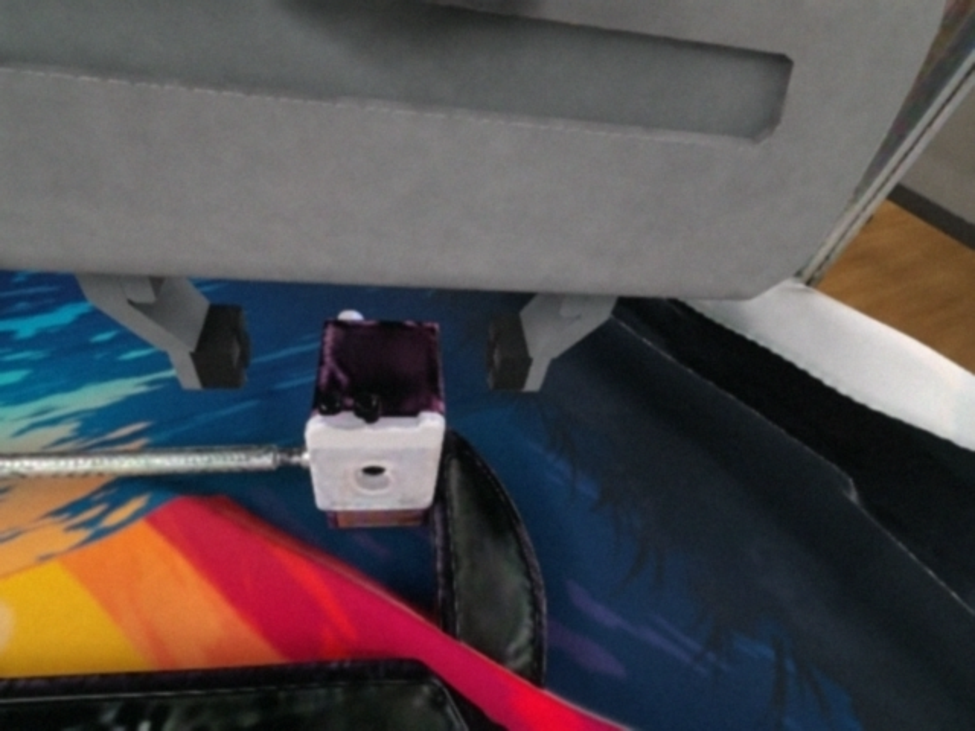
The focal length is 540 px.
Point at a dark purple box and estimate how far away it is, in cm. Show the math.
Location: (381, 401)
Opposite edges: (311, 415), (443, 433)
Size in pixels = sqrt((443 - 311)**2 + (433 - 415)**2) = 133 px
Physical size ~ 4.3 cm
Depth = focal length * physical size / size in pixels = 540 * 4.3 / 133 = 17.5 cm
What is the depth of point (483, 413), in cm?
29.3
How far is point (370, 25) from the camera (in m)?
0.080
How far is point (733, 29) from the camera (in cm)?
8.5
